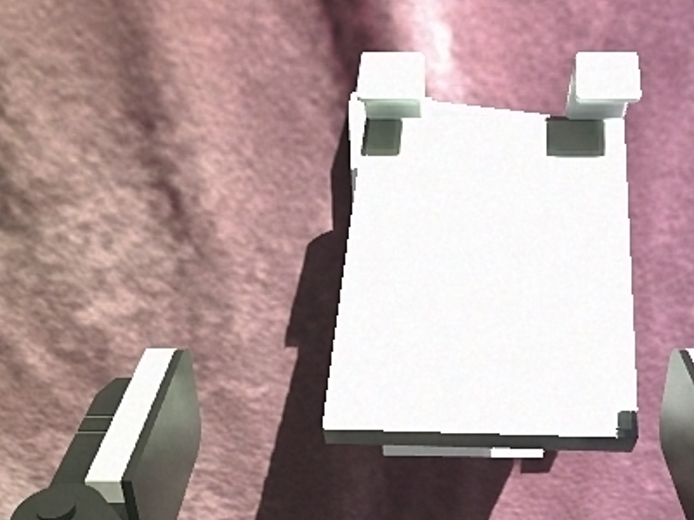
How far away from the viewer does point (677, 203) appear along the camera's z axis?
245mm

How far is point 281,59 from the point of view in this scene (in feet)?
0.783

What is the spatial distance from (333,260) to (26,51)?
3.78 inches

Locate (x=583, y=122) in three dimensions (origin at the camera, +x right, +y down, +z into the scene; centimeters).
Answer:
(5.6, -3.3, 21.8)

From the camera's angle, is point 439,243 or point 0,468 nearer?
point 439,243

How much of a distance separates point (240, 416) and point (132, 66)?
0.113 meters

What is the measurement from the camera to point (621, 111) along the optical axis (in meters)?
0.215

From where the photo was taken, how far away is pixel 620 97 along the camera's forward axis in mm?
197

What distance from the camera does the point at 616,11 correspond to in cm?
22.4

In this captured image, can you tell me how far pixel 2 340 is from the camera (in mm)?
288

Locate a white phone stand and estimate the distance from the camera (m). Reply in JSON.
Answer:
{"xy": [467, 198], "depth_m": 0.207}

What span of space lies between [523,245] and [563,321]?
21 mm

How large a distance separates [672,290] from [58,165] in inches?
6.86

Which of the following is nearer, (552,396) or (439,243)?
(552,396)

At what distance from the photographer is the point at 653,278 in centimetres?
25.7

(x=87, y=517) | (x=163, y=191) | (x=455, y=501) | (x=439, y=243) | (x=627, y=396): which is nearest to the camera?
(x=87, y=517)

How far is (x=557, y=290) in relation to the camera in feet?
0.626

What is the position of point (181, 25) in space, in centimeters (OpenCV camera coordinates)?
(-4.1, -5.8, 23.7)
